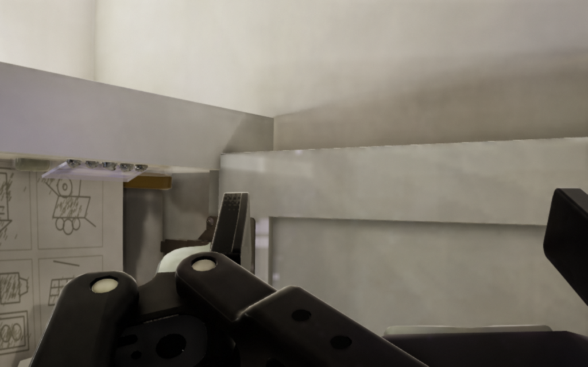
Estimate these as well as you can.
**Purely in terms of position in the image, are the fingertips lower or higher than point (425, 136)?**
In the image, the fingertips appear lower than point (425, 136).

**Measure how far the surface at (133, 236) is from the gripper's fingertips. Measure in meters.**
From the end effector fingertips to the surface at (133, 236) it is 0.408 meters.

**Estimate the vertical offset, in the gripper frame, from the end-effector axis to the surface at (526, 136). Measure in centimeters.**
In the tool frame, the vertical correction needed to align with the surface at (526, 136) is 5.8 centimeters down.

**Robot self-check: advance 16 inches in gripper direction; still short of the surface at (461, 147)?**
no

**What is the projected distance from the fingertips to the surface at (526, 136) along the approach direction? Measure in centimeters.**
The along-axis distance from the fingertips to the surface at (526, 136) works out to 23.9 centimeters.

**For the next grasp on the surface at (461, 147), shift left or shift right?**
To grasp the surface at (461, 147), the jaws have to slide right.

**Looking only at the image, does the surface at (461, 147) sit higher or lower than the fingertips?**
The surface at (461, 147) is higher in the image.

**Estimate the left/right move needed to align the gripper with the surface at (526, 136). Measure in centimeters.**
Laterally, the surface at (526, 136) lies away from the gripper tips by 15.2 centimeters right.

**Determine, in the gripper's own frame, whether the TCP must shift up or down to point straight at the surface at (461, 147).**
For pointing at the surface at (461, 147), the required vertical shift in the gripper's own frame is down.

